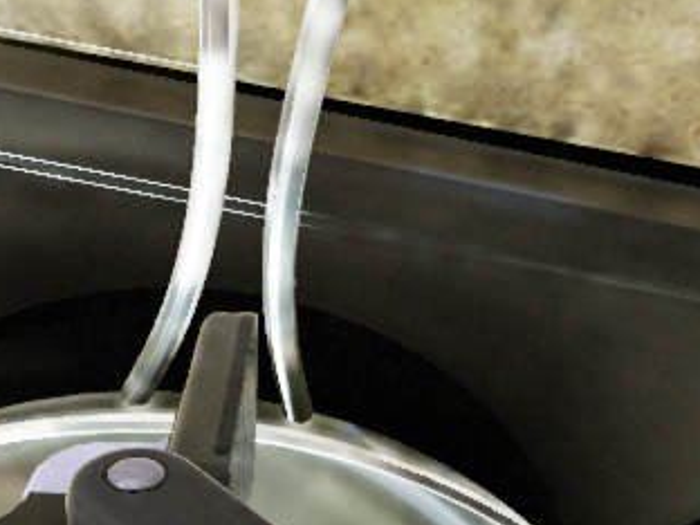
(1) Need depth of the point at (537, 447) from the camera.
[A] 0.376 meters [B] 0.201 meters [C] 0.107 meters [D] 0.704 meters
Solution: A
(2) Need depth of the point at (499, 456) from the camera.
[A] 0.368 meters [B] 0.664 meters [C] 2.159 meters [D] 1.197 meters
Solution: A
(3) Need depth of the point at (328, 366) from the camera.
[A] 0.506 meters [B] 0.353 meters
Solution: B
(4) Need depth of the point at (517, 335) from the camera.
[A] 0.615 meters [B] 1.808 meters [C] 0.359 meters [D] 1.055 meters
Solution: C
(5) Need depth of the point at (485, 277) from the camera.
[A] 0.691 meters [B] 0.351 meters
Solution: B
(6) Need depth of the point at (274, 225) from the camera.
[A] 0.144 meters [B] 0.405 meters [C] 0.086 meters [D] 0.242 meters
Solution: D
